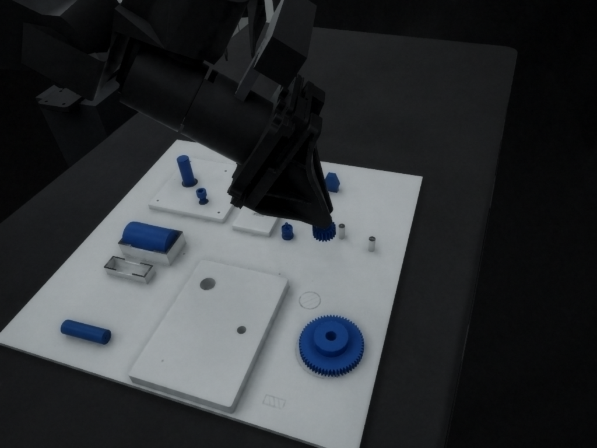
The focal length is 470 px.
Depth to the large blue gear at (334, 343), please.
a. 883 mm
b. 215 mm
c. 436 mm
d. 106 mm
c
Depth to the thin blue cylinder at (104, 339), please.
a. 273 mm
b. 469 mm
b
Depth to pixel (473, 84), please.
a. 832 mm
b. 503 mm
a
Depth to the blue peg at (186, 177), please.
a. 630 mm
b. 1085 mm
a
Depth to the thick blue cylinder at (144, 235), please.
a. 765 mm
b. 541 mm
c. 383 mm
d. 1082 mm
b
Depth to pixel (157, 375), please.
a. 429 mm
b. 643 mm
a
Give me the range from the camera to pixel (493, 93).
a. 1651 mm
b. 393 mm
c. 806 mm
c
